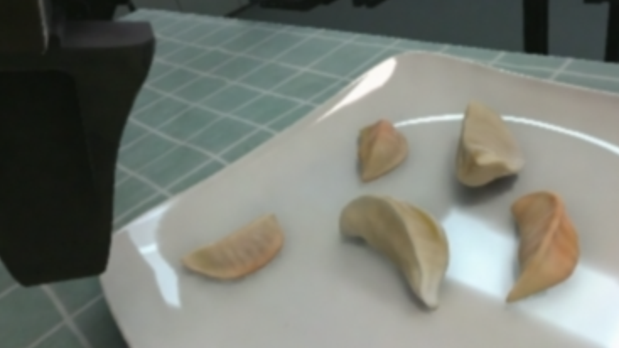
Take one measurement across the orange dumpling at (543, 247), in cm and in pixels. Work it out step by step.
Physical size ≈ 2.2 cm
Edge pixels: (518, 247), (579, 249)
Size in pixels = √((579 - 518)² + (249 - 247)²) = 61 px
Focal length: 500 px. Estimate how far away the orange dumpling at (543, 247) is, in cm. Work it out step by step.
Depth = focal length × physical size / size in pixels = 500 × 2.2 / 61 = 18.0 cm
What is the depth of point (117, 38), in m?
0.102
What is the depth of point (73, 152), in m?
0.121
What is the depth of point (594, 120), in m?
0.249
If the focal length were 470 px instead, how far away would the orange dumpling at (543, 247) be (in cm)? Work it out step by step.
Depth = focal length × physical size / size in pixels = 470 × 2.2 / 61 = 17.0 cm
